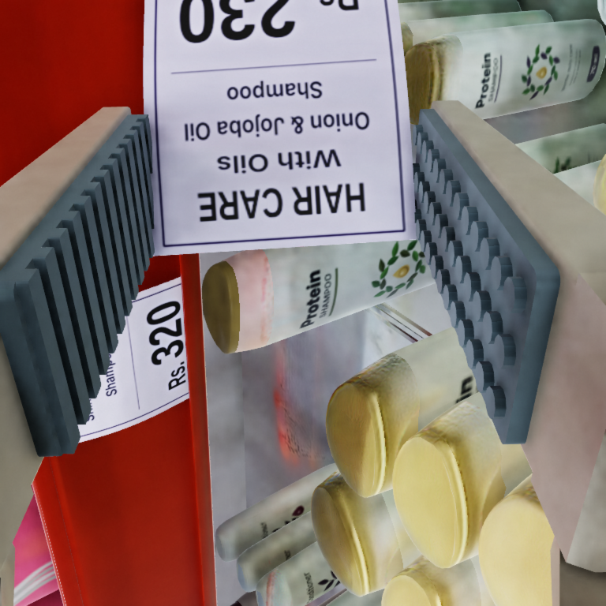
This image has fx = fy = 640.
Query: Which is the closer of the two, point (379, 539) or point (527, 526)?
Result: point (527, 526)
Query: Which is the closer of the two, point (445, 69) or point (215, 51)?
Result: point (215, 51)
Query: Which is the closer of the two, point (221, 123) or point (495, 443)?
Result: point (221, 123)
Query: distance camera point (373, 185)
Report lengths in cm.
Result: 9.9 cm
